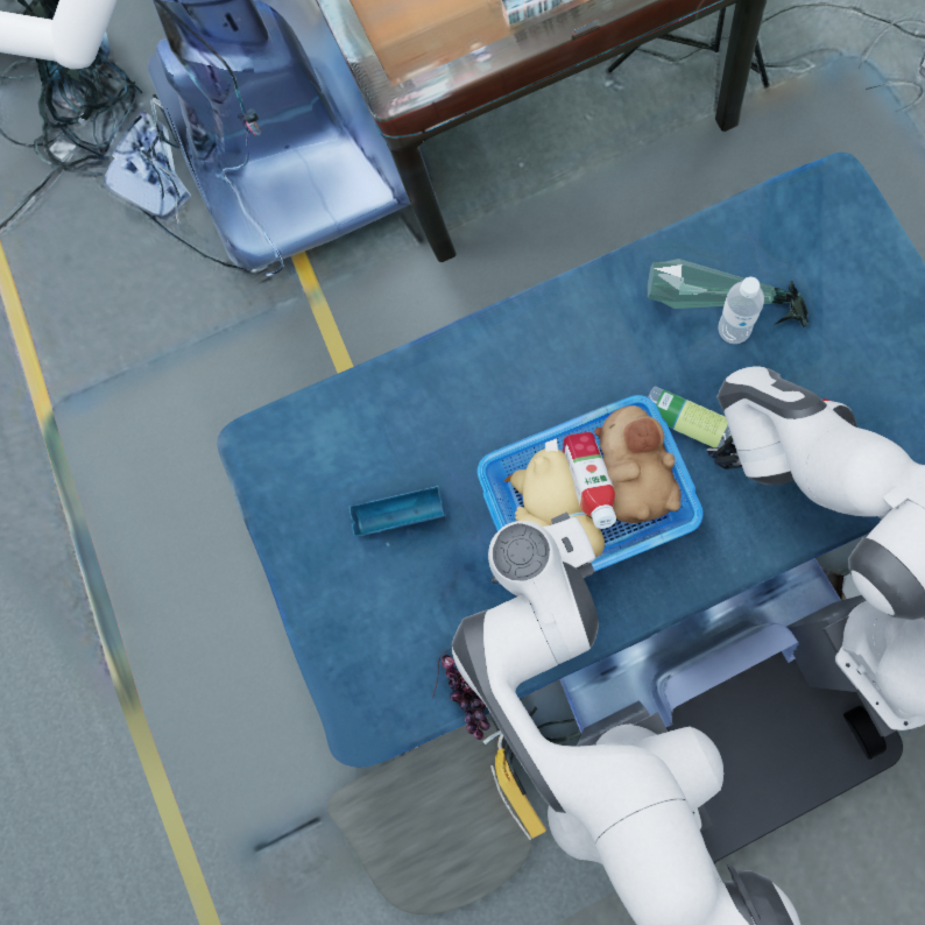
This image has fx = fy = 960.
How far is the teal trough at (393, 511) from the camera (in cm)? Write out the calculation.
Physical size ≈ 17.8 cm
Edges: (351, 521), (443, 500)
Apparent size = sqrt((443 - 351)^2 + (521 - 500)^2) = 94 px
Depth = focal length * physical size / apparent size = 960 * 17.8 / 94 = 181.8 cm
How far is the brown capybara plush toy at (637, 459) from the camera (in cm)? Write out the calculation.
Physical size ≈ 20.4 cm
Edges: (625, 406), (652, 519)
Apparent size = sqrt((652 - 625)^2 + (519 - 406)^2) = 116 px
Depth = focal length * physical size / apparent size = 960 * 20.4 / 116 = 168.8 cm
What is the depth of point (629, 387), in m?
1.85
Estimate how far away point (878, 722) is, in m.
1.66
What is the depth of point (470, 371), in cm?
188.2
